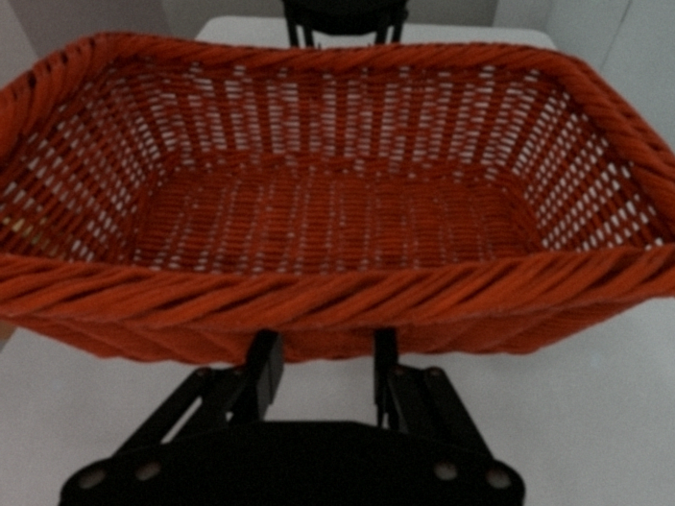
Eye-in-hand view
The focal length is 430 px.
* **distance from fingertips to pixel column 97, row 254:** 0.135 m
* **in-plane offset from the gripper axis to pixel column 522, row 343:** 0.081 m right, 0.014 m down
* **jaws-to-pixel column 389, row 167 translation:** 0.029 m right, 0.047 m up, 0.158 m forward
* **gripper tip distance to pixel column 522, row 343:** 0.087 m
